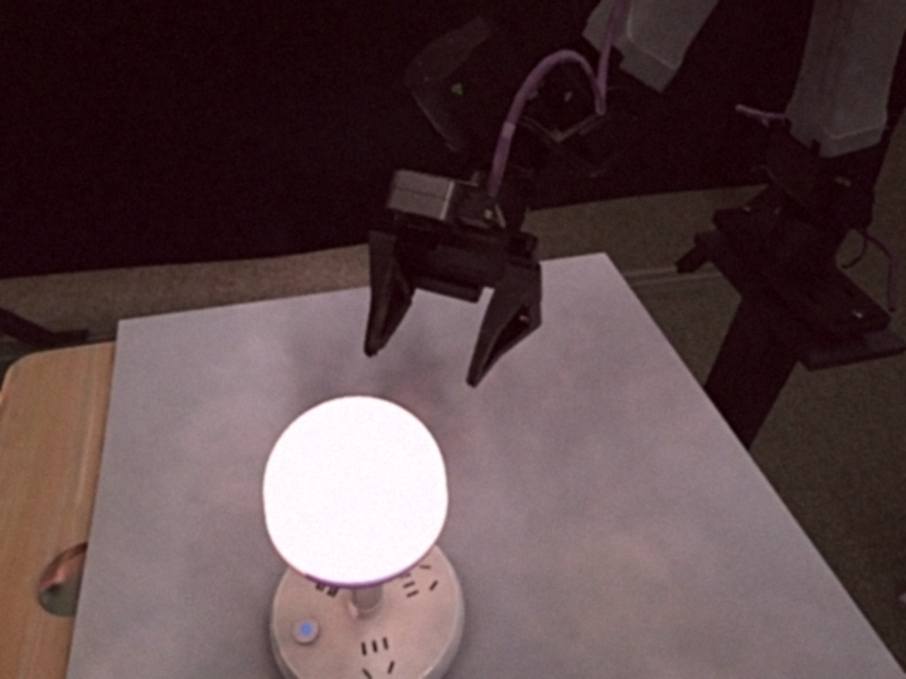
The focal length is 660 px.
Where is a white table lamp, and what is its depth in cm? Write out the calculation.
Location: (357, 508)
Opposite edges: (273, 543), (438, 536)
Apparent size = √((438 - 273)² + (543 - 536)²) = 165 px
Physical size ≈ 7.6 cm
Depth = focal length · physical size / apparent size = 660 · 7.6 / 165 = 30.4 cm
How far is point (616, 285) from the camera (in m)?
0.681
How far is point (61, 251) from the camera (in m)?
1.610
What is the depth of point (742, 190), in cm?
204.6
